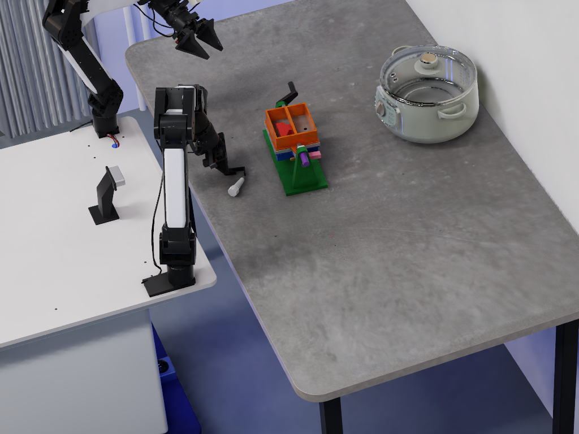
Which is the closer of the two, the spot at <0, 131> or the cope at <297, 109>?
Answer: The cope at <297, 109>
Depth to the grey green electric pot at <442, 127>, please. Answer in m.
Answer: About 4.47 m
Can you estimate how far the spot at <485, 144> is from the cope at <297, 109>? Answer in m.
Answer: About 0.47 m
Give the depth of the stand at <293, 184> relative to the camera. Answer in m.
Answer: About 4.43 m
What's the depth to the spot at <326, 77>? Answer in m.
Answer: About 4.76 m
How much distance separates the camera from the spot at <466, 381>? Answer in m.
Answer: About 4.96 m
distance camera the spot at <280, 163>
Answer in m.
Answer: About 4.50 m
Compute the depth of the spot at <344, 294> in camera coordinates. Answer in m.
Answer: About 4.17 m
